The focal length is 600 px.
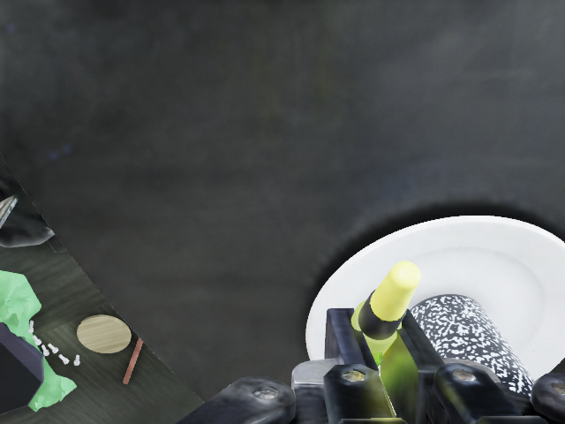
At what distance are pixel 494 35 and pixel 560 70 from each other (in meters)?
0.04

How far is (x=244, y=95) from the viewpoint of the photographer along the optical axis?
0.31 m

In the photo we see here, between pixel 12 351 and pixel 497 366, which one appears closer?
pixel 497 366

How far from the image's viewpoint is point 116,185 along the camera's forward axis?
342 millimetres

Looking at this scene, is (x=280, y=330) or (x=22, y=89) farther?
(x=280, y=330)

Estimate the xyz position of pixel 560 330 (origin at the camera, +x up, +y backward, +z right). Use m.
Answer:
(-0.082, -0.412, 0.191)

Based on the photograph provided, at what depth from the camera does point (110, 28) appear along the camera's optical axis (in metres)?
0.29

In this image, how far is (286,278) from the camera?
15.33 inches

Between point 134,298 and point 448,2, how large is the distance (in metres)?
0.26

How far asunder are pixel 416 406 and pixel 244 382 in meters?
0.04

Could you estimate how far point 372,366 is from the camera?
133 mm

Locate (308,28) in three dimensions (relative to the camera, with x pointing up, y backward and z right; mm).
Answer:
(90, -293, 13)

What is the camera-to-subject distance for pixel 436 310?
38.2 centimetres

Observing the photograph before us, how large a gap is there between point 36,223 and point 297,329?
32.82 inches

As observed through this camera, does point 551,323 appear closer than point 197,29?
No

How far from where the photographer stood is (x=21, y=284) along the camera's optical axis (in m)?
1.29

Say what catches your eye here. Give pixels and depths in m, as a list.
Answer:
- reddish-pink rod [131, 367]: 1.464 m
- yellow-green marker [391, 308]: 0.132 m
- beige disc [105, 340]: 1.411 m

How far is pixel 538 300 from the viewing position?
0.40 metres
